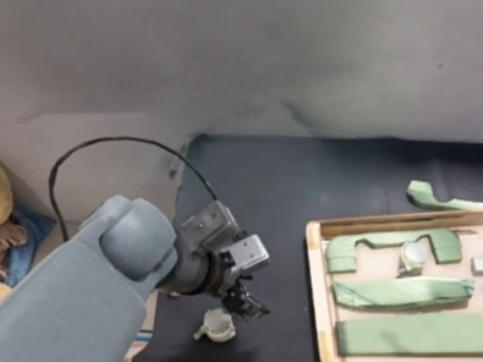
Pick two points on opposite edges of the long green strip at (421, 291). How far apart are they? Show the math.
Real size ≈ 23.4 cm
Endpoints: (335, 295), (473, 290)
Size in the image = √((473 − 335)² + (295 − 290)²) = 138 px
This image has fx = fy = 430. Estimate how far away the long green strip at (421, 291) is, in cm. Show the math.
Distance from the camera = focal length × real size / size in the image = 430 × 23.4 / 138 = 72.9 cm
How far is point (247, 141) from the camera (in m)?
1.029
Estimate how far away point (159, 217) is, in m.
0.441
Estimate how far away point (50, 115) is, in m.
1.055
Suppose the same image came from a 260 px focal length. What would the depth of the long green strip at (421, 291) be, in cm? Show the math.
Distance from the camera = focal length × real size / size in the image = 260 × 23.4 / 138 = 44.1 cm
